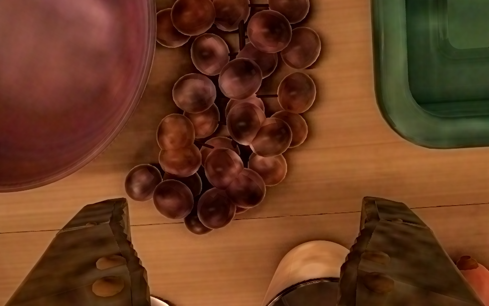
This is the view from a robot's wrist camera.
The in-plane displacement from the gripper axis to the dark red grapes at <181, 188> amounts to 3.4 centimeters left and 2.1 centimeters down.
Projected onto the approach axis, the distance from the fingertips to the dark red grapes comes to 6.4 centimeters.
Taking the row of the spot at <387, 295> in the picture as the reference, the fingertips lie above it.
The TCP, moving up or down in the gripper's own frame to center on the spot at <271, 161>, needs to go 1.0 centimeters down.
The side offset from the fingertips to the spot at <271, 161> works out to 1.3 centimeters right.
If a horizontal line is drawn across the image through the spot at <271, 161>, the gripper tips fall below it.
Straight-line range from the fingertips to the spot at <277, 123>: 7.0 centimeters.
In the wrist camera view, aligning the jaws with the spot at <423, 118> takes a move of 7.1 centimeters right and 3.0 centimeters up.
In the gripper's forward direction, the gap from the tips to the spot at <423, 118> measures 2.1 centimeters.
